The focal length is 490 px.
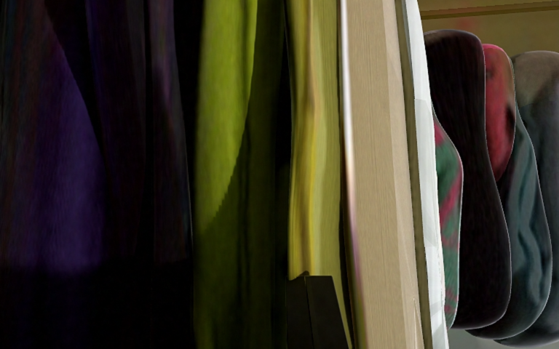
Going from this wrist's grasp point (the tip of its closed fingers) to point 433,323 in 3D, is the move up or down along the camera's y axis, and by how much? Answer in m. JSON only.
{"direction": "down", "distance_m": 0.037}

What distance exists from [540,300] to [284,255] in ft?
1.677

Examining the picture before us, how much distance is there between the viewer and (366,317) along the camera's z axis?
0.451 feet

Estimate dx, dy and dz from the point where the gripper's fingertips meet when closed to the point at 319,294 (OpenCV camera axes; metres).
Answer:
(0.002, -0.007, -0.013)

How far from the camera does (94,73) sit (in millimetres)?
131

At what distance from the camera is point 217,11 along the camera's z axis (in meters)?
0.132

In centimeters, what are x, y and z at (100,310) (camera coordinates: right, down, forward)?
(-4.9, 3.8, 13.5)

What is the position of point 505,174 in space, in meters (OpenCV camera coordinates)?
(0.264, 0.000, 0.571)

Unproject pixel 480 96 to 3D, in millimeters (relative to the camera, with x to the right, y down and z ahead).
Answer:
(215, -84, 524)

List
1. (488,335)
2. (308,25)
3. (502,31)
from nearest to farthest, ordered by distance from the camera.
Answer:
1. (308,25)
2. (488,335)
3. (502,31)

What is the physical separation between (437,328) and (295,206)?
0.481 feet

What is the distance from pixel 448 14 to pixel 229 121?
853mm

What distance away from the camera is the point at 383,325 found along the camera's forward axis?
15.0cm

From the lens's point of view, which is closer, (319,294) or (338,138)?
(319,294)

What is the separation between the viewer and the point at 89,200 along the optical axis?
0.134m

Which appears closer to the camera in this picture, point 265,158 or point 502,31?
point 265,158

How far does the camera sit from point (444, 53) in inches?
20.61

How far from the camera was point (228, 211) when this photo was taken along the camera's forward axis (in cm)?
13.2

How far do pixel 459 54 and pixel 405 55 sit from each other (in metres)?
0.305

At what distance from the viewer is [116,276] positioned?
13.8cm

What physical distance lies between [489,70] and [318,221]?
0.496 metres

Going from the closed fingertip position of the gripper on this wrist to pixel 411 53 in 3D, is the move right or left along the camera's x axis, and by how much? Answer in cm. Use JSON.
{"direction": "right", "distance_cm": 6.0}

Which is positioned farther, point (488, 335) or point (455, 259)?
point (488, 335)

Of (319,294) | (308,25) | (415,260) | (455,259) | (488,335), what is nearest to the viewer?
(319,294)

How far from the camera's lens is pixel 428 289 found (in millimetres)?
232

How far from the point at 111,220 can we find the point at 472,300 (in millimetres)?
495

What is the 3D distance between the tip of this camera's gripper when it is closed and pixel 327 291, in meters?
0.014
